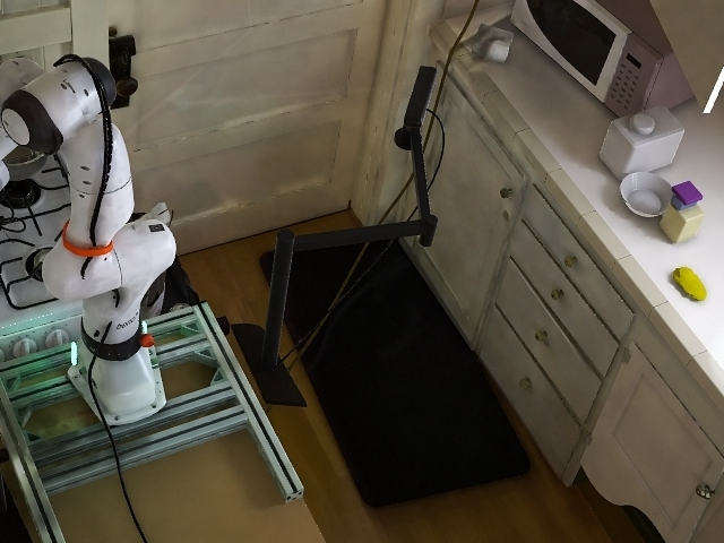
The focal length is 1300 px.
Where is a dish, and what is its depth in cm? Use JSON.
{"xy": [651, 192], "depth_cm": 324.3}
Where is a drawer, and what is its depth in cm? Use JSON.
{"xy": [585, 334], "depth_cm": 335.5}
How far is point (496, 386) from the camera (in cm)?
393.8
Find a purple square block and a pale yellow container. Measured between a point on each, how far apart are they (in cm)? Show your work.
Purple square block: at (684, 189), depth ≈ 308.9 cm
Pale yellow container: at (684, 220), depth ≈ 308.4 cm
Gap in the image plane ≈ 7.3 cm
Depth gap = 308.9 - 308.4 = 0.5 cm
Distance = √(gap in the image plane² + depth gap²) = √(7.3² + 0.5²) = 7.3 cm
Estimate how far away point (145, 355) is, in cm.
261.9
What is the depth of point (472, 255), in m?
3.799
